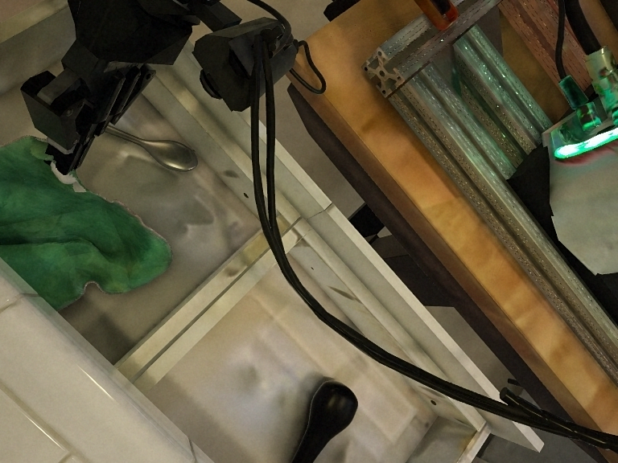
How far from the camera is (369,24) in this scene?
1.407 feet

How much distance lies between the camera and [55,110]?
0.261 m

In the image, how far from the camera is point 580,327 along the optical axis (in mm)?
445

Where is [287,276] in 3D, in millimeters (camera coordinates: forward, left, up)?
(228, 11, -24)

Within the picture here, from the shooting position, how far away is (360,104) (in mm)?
412

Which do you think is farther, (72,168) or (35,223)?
(35,223)

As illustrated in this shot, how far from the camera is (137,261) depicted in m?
0.435

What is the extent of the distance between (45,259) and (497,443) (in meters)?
1.359

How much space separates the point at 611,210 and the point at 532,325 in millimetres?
144

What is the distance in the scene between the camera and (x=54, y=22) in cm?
41.2

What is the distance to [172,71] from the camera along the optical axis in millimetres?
436

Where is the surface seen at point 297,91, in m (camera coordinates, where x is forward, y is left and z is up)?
(0.441, 0.012, 0.144)

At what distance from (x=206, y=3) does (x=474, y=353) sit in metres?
1.465

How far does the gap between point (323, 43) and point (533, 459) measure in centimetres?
126.7

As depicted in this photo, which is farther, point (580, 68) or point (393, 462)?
point (393, 462)

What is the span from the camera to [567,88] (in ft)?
1.303

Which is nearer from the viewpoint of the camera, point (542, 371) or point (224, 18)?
point (224, 18)

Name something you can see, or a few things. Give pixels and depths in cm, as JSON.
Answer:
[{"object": "spoon", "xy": [165, 149], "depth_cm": 48.1}]
